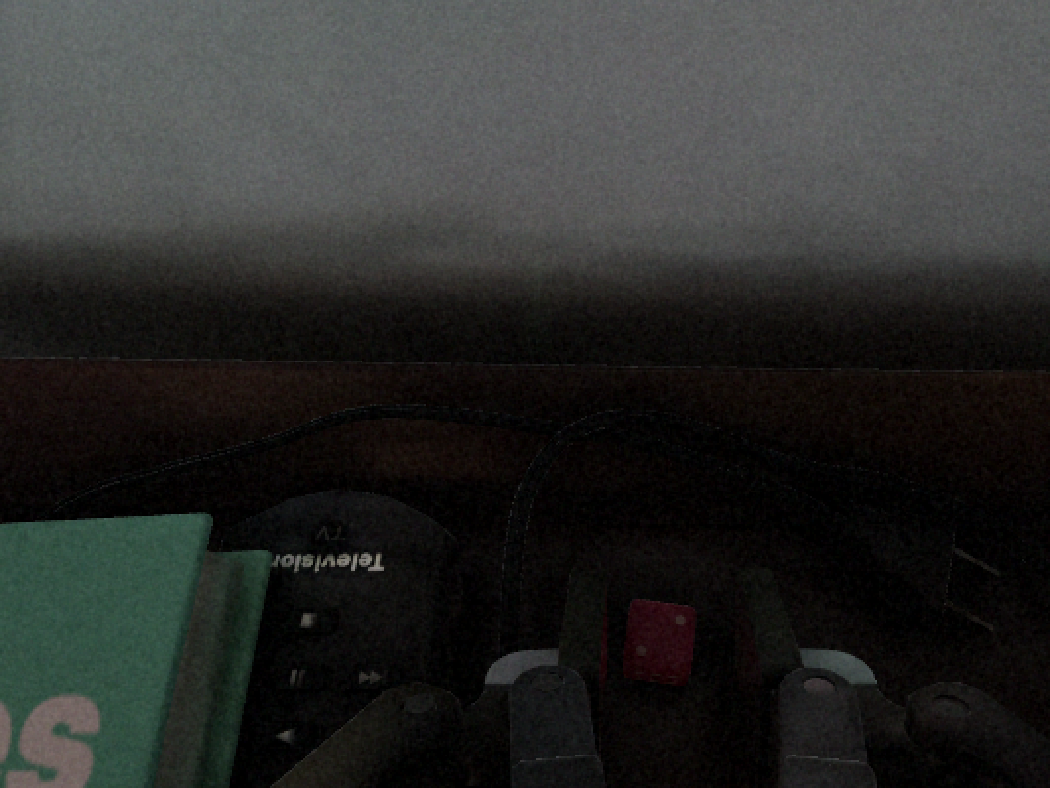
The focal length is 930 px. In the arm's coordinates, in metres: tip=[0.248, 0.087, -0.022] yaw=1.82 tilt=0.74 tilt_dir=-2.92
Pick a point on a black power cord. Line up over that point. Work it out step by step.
Black power cord: pixel (881, 554)
Spot straight below the gripper: (669, 617)
Gap right in the picture ≈ 0.045 m
Gap up in the picture ≈ 0.011 m
Picture right, in the arm's axes = (cos(yaw), sin(yaw)) = (cos(1.82), sin(1.82)) = (-0.247, 0.969)
Picture up, in the arm's axes = (-sin(yaw), cos(yaw)) = (-0.969, -0.247)
Move = gap right × picture right + gap up × picture up = 0.045 × (-0.247, 0.969) + 0.011 × (-0.969, -0.247) = (-0.022, 0.041) m
New position = tip + move = (0.248, 0.087) + (-0.022, 0.041) = (0.226, 0.128) m
Distance to move = √((-0.022)² + 0.041²) = 0.047 m
Lined up before moving (within 0.02 m)? 0.047 ≥ 0.02, so no
